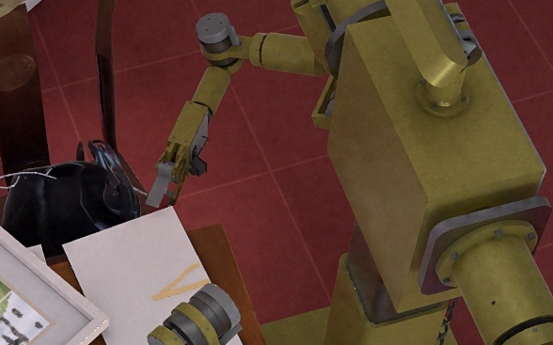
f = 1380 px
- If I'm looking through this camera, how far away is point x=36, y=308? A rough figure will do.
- 7 feet
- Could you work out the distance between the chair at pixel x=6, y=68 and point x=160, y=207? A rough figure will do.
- 1 foot
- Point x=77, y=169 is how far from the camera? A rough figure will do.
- 8 feet
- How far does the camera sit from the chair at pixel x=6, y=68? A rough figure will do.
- 8 feet
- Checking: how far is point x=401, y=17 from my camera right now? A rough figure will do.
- 5 feet
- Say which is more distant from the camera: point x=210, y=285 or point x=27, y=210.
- Point x=27, y=210
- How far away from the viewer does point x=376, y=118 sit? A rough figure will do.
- 6 feet
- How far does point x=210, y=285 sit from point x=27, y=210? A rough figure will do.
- 3 feet
